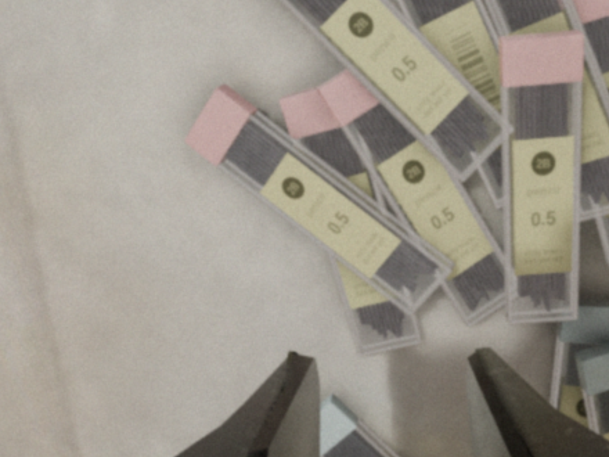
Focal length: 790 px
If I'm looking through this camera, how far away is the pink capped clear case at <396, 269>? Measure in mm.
197
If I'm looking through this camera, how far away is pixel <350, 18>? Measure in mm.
180
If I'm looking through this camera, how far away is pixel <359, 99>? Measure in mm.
188
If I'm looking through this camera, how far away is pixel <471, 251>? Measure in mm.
200
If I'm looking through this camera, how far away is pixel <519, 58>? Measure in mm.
172
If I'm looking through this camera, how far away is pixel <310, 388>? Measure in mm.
140
